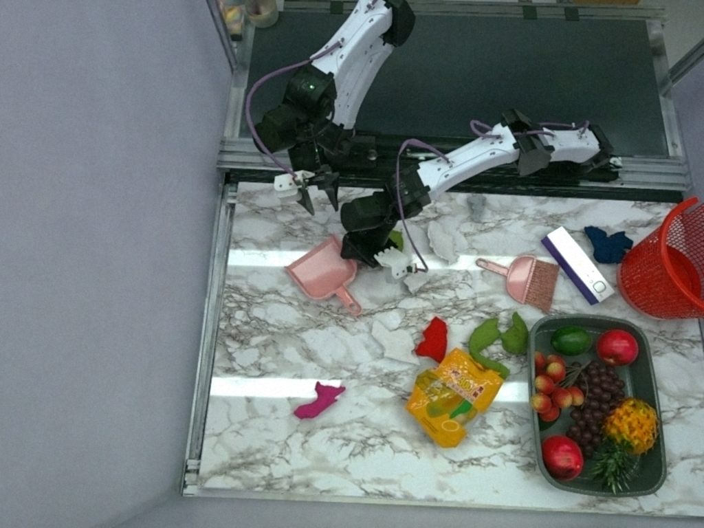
Which is the more distant of the dark blue irregular scrap seen at (603, 249) and the red basket seen at (655, 267)? The dark blue irregular scrap.
Give me the depth of the red apple seen at (619, 353). ~94.2 centimeters.
Range to point (620, 399)? ~92.4 centimeters.
Is the orange snack bag seen at (454, 408) nearer to the camera than the pink dustpan seen at (318, 263), or the other way round? The orange snack bag.
